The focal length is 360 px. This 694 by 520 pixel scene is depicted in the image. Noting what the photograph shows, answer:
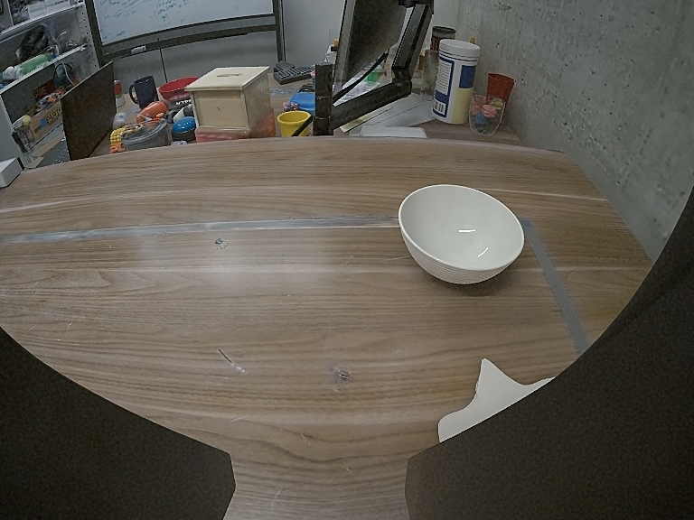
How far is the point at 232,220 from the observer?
466 mm

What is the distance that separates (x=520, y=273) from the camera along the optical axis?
403 mm

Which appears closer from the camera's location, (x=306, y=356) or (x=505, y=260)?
(x=306, y=356)

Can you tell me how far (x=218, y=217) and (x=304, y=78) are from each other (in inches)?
36.00

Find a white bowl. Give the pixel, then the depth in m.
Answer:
(467, 233), 0.422 m

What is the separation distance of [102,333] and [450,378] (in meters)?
0.376

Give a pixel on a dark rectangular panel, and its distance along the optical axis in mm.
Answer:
(95,116), 804 mm

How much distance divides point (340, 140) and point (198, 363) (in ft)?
1.536

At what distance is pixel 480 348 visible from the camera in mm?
332

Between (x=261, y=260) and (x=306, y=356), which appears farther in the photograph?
(x=261, y=260)

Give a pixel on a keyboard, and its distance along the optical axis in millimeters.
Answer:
[284, 78], 1130 millimeters

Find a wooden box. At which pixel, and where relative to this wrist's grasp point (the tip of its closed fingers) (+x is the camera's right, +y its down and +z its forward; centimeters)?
[239,85], offset (-20.3, -39.1, 53.9)

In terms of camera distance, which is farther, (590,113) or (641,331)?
(590,113)

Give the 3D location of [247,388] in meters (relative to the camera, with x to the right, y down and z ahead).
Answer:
(-0.091, 0.117, 0.301)

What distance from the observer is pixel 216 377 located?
12.08 inches

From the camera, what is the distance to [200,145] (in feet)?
2.065

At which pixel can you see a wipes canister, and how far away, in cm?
[454,92], 83.3 cm

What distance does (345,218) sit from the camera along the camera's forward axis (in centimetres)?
46.9

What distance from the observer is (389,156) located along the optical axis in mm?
589

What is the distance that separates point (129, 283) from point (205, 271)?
0.341 ft

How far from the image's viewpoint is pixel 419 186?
1.725 ft

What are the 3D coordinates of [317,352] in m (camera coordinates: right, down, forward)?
(-0.028, 0.088, 0.330)
